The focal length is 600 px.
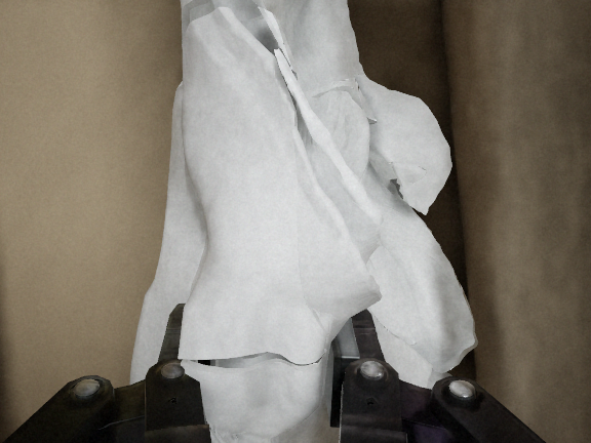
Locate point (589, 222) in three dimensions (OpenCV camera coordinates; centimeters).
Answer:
(5.7, 0.0, 12.2)

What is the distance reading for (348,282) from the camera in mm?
132

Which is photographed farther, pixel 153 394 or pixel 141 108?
pixel 141 108

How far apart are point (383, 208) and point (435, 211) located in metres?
0.046

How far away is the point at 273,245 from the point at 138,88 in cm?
13.8

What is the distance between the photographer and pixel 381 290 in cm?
19.7

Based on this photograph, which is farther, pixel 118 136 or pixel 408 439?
pixel 118 136

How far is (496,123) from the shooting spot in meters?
0.177

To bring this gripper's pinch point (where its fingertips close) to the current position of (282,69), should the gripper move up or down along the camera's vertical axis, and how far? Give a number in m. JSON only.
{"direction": "up", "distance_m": 0.057}

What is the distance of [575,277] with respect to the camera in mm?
131

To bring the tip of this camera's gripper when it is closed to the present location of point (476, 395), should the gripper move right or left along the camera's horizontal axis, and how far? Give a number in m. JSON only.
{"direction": "right", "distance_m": 0.047}

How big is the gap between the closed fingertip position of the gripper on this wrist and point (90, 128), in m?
0.114

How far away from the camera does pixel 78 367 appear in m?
0.242

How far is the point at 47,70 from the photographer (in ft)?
0.785

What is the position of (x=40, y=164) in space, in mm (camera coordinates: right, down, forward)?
(-104, -23, 241)

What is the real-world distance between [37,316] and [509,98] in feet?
0.638

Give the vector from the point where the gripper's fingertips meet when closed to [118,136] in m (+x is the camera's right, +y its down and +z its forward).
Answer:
(-0.063, -0.062, 0.056)

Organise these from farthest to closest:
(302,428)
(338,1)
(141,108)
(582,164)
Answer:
(141,108)
(338,1)
(302,428)
(582,164)

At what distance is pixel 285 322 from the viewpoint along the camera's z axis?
5.11 inches

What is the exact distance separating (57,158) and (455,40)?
0.159 m

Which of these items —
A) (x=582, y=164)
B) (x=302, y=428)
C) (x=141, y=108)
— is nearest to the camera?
(x=582, y=164)

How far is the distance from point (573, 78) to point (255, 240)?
7.1cm

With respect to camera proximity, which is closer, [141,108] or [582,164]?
[582,164]

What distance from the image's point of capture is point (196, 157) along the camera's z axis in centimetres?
14.5

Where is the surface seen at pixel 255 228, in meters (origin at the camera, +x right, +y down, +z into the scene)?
(-0.008, 0.001, 0.128)

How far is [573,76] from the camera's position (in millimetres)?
122

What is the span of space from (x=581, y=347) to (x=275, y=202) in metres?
0.072
